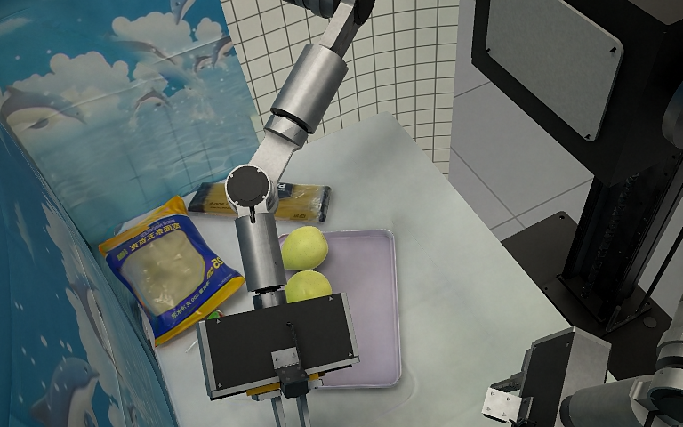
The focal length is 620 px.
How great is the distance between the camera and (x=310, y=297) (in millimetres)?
992

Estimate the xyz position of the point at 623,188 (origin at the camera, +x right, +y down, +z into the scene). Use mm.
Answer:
(510, -46, 1129)

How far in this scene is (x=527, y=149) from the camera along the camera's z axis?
2235 millimetres

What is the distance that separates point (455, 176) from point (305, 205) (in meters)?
1.131

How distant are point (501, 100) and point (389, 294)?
1.555 m

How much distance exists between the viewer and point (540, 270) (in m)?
1.536

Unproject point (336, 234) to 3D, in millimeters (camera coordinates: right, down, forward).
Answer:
(-9, 38, 1138)

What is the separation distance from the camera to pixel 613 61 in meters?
0.649

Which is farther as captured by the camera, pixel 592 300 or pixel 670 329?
pixel 592 300

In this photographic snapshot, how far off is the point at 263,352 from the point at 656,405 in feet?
1.190

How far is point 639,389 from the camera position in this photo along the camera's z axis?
0.473m

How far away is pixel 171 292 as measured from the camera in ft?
3.486

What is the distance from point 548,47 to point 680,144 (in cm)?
18.3

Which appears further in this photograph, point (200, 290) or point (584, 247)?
point (584, 247)

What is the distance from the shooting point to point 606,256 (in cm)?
132.2

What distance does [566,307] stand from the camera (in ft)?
4.759

